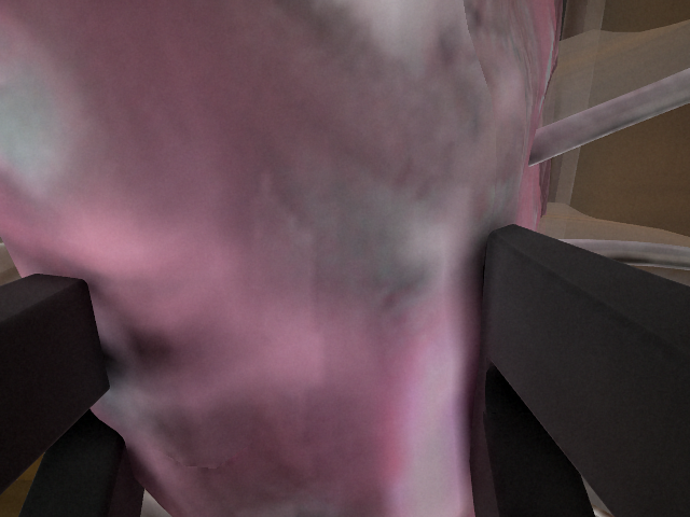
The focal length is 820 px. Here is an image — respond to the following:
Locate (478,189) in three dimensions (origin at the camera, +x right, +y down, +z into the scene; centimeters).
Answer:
(1.0, -0.5, 6.0)

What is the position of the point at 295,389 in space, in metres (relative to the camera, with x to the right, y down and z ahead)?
(-0.004, 0.010, 0.062)

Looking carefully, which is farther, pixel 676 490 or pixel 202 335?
pixel 202 335

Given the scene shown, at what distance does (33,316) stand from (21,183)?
1.1 centimetres

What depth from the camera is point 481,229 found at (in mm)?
63

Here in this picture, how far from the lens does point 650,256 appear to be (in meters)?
0.09

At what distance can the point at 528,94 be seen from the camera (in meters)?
0.07

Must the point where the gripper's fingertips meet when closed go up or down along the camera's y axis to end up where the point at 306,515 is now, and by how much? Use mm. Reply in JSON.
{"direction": "down", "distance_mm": 18}

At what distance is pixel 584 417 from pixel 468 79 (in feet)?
0.08

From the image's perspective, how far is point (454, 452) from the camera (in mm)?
71

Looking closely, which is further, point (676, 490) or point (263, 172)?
point (263, 172)

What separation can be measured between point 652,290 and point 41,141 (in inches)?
1.52

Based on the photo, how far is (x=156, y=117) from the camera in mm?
52

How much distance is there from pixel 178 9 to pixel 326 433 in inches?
1.33

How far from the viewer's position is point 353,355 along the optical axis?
62mm

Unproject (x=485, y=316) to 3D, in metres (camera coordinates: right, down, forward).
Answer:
(0.011, 0.005, 0.065)

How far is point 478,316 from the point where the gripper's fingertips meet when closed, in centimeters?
1.9

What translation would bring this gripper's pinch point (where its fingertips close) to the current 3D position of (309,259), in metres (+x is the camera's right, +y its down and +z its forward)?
(0.001, -0.003, -0.022)

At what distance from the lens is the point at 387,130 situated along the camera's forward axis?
0.05m

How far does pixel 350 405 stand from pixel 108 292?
2.0 centimetres

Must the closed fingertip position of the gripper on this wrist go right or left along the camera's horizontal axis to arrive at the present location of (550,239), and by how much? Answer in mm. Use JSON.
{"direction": "right", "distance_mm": 19}

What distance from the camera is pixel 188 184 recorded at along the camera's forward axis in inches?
2.14

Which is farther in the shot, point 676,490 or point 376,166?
point 376,166

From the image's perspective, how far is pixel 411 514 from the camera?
0.07m

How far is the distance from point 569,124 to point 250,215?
40 mm
